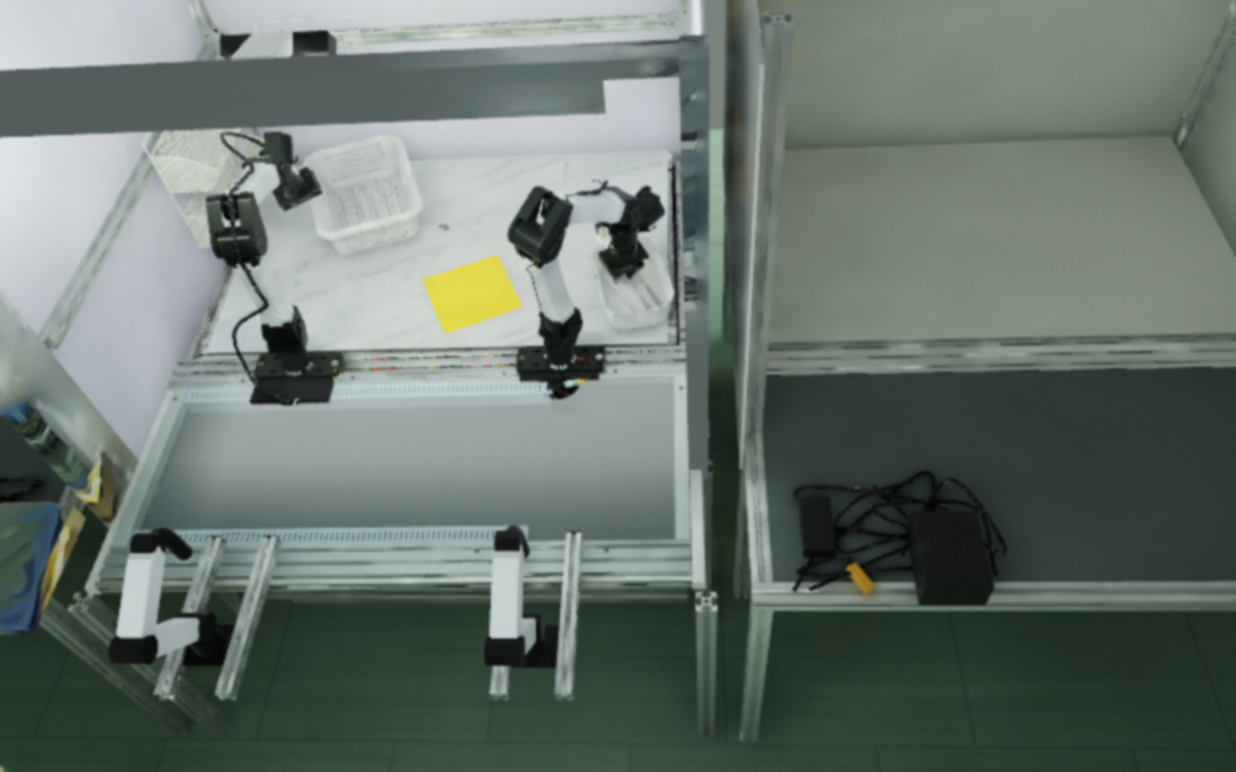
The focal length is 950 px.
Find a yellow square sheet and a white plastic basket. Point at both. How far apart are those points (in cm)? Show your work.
Yellow square sheet: at (459, 287), depth ≈ 234.7 cm
White plastic basket: at (324, 216), depth ≈ 244.9 cm
Offset in the image plane ≈ 41.2 cm
Depth offset = 244.9 - 234.7 = 10.2 cm
Distance = √(offset in the image plane² + depth offset²) = √(41.2² + 10.2²) = 42.4 cm
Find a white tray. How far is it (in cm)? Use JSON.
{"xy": [652, 269], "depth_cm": 233.8}
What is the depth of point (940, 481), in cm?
190.4
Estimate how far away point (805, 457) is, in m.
1.963
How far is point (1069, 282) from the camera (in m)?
2.217
